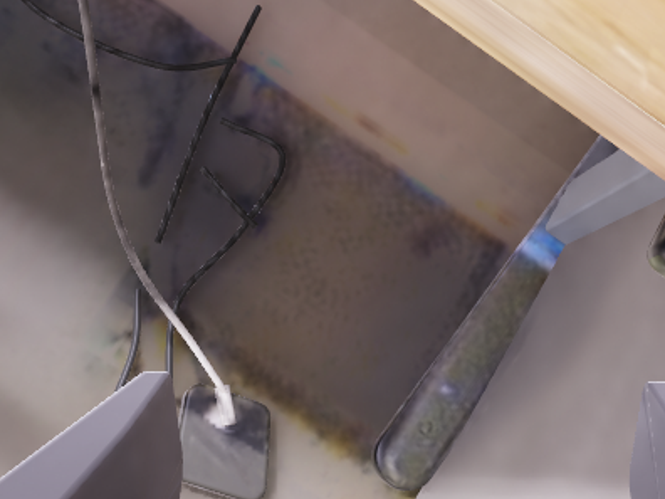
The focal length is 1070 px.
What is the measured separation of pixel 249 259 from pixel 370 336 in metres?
0.17

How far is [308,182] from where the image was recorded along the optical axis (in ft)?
4.16

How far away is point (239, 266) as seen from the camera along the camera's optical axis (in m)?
1.22

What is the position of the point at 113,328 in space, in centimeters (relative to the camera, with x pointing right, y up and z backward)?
(-23.7, -8.5, -116.9)

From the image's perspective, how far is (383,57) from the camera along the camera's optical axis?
4.367 feet

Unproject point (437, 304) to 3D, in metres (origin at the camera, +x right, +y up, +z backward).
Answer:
(0.124, -0.066, -1.271)

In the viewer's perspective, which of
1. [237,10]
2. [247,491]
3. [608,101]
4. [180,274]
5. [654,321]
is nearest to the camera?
[608,101]

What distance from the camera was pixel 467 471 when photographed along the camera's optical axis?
1.11m

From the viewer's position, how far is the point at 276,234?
4.072 ft

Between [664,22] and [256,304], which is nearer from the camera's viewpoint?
[664,22]

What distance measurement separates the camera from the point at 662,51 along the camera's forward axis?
378 millimetres

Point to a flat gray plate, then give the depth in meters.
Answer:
[244, 457], 1.137 meters

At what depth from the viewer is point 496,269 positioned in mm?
1302

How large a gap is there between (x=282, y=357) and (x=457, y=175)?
31.7 cm

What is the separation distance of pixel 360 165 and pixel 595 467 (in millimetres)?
543

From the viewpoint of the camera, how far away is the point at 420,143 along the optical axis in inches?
51.81

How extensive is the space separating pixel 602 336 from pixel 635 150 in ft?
2.12

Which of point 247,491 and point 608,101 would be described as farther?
point 247,491
